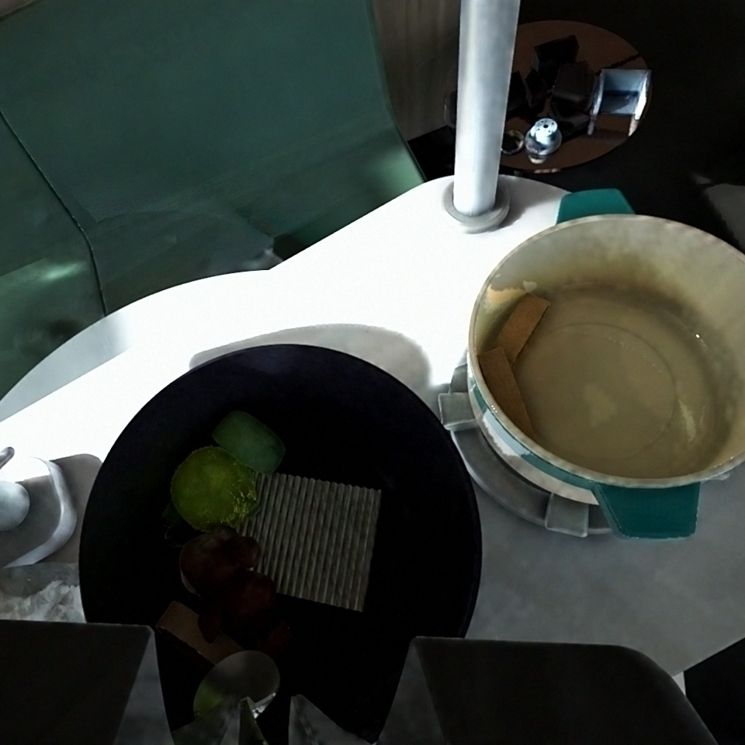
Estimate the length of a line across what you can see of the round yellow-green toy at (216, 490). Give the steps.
Physical span ≈ 7.8 cm
Edges: (168, 545), (272, 430)
Span in the image = √((272 - 168)² + (545 - 430)²) = 155 px
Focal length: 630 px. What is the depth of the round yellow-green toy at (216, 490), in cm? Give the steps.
Depth = focal length · physical span / span in the image = 630 · 7.8 / 155 = 31.7 cm
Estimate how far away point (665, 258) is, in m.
0.293
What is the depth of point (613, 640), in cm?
29.5
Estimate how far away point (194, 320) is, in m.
0.417
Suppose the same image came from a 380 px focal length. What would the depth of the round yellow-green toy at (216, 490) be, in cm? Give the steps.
Depth = focal length · physical span / span in the image = 380 · 7.8 / 155 = 19.1 cm
